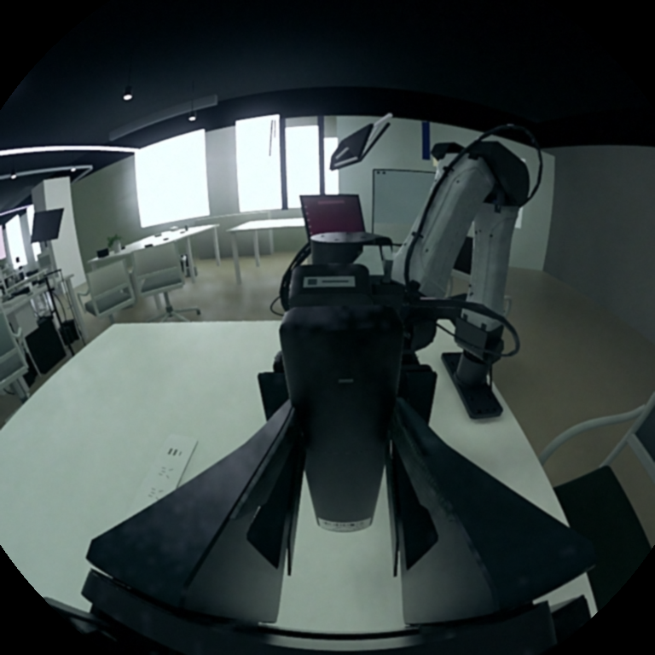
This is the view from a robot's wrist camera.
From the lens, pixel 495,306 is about 36.3 cm away.
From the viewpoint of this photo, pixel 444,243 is 26.1 cm away.
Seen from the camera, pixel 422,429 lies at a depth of 6.9 cm.
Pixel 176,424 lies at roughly 40.9 cm from the camera.
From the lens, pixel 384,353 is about 7.3 cm away.
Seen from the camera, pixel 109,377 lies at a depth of 51.2 cm.
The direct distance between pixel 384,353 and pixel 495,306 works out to 38.1 cm.
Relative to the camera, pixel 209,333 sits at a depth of 70.5 cm.
